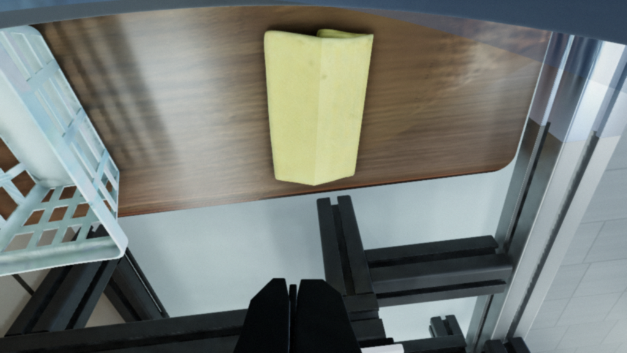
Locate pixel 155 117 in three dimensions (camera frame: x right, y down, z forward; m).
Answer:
(-0.107, -0.039, 0.230)

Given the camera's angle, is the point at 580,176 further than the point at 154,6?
Yes

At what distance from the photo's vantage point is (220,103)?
8.94 inches

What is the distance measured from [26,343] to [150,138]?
0.670 ft

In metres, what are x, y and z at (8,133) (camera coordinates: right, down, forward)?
(-0.203, -0.029, 0.227)

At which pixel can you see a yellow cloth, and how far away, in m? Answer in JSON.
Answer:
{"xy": [310, 124], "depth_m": 0.223}

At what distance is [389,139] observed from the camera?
252 mm

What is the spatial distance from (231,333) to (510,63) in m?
0.288

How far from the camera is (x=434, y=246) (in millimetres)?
316

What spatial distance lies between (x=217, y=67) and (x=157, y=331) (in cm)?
21.2

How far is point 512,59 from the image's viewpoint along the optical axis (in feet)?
0.731

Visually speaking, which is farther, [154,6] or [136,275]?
[136,275]

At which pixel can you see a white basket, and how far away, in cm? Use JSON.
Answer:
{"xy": [61, 161], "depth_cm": 17.0}

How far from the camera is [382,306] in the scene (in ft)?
1.021

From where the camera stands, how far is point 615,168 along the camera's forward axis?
1415mm

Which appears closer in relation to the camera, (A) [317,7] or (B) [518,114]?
(A) [317,7]

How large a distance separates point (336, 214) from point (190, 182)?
17.4 centimetres

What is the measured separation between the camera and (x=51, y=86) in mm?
211

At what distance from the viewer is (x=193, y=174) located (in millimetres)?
258
